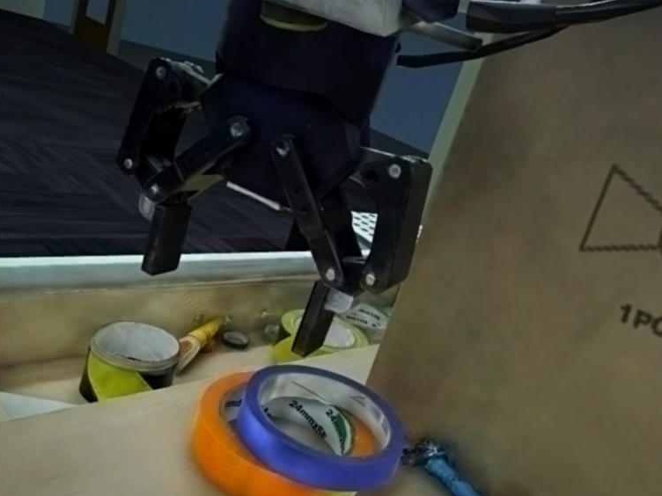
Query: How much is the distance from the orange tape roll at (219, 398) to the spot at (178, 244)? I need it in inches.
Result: approx. 4 in
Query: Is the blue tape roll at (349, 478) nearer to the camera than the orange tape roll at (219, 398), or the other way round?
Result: the blue tape roll
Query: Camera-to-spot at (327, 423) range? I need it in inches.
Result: approx. 17 in
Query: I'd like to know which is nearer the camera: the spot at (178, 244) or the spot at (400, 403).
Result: the spot at (178, 244)
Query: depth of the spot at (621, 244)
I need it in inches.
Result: approx. 14 in
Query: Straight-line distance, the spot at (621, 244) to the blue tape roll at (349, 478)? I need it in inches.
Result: approx. 7 in
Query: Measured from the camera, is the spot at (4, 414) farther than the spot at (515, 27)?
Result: yes
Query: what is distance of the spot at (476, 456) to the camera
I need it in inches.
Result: approx. 16 in
